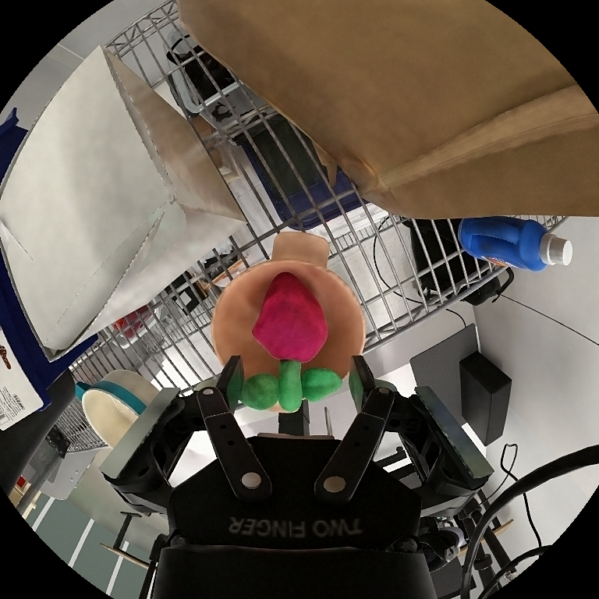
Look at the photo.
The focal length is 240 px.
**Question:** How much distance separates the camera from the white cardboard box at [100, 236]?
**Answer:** ~0.074 m

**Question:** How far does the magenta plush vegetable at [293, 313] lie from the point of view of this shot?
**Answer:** ~0.182 m

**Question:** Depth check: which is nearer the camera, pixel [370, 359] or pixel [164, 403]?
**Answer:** pixel [164, 403]

